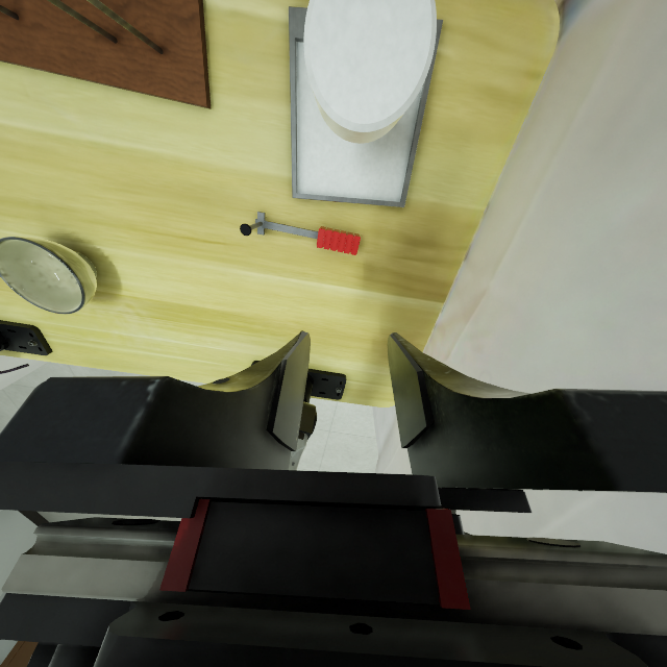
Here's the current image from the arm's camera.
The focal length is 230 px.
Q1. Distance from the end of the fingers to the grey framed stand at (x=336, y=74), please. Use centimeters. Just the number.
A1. 13

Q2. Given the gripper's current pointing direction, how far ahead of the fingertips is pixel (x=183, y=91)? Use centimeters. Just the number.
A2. 29

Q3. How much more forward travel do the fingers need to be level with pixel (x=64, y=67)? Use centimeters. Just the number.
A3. 30

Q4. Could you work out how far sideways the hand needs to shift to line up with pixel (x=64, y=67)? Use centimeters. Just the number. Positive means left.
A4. 32

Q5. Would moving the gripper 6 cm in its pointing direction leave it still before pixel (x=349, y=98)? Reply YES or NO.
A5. YES

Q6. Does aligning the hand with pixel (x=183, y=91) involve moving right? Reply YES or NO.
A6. NO

